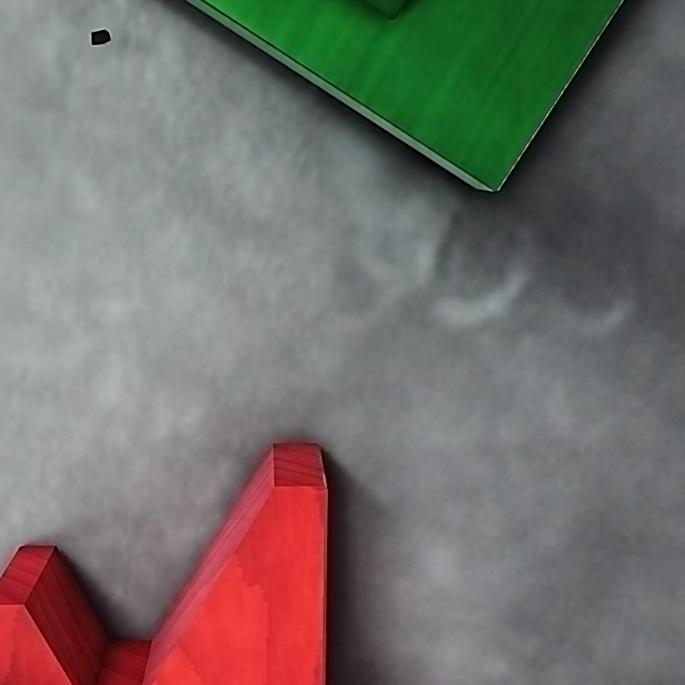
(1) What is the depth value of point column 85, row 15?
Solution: 0.113 m.
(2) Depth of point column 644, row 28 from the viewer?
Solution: 0.119 m.
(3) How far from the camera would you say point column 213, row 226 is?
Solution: 0.119 m.
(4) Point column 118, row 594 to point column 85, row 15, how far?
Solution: 0.077 m.
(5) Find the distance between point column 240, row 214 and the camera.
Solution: 0.119 m.
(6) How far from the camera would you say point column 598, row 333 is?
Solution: 0.126 m.
